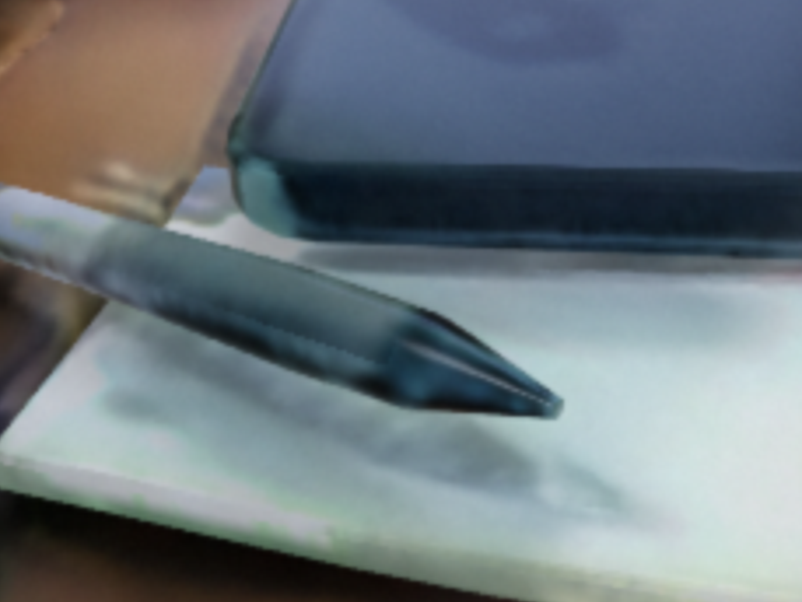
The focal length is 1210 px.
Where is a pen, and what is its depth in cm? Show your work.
Pixel: (365, 348)
Edges: (221, 342), (253, 252)
Size in pixels = sqrt((253 - 221)^2 + (342 - 252)^2) = 96 px
Physical size ≈ 1.0 cm
Depth = focal length * physical size / size in pixels = 1210 * 1.0 / 96 = 12.6 cm
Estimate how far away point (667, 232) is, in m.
0.145
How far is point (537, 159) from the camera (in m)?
0.147
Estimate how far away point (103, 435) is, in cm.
13.5
